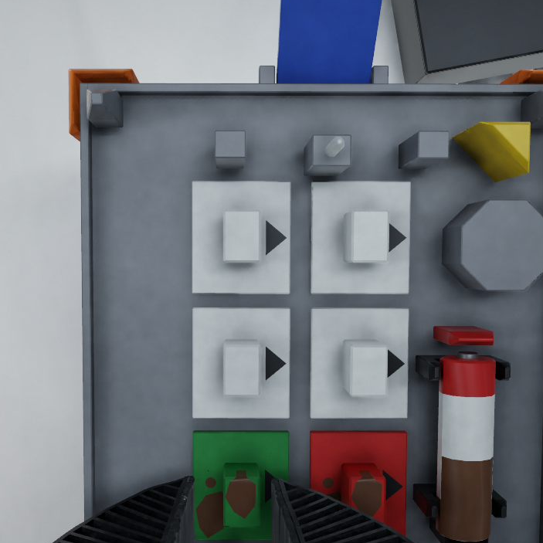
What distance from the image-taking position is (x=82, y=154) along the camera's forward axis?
0.700 feet

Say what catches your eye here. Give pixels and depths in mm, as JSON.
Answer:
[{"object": "battery", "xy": [470, 370], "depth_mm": 202}, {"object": "white key", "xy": [225, 340], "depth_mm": 216}]

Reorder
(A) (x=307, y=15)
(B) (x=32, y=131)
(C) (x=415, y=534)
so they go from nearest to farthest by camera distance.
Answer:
(A) (x=307, y=15) → (C) (x=415, y=534) → (B) (x=32, y=131)

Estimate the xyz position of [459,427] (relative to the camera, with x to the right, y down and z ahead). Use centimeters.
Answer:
(5.0, 4.1, 20.4)

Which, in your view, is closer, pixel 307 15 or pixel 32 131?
pixel 307 15

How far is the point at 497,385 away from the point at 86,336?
0.393 ft

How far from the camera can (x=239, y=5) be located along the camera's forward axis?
0.351m

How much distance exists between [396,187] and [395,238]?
0.57 inches

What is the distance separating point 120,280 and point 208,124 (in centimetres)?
5.1

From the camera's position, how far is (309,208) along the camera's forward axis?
222 millimetres

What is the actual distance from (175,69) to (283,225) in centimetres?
16.0

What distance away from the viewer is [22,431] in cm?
34.8

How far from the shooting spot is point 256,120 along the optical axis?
220 millimetres

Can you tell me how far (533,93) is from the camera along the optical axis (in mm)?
216

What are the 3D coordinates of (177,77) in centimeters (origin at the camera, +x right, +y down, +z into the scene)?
(-4.3, -8.8, 35.0)

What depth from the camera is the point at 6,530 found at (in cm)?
34.9

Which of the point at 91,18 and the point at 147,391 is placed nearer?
the point at 147,391

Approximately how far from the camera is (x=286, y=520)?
17.5 cm
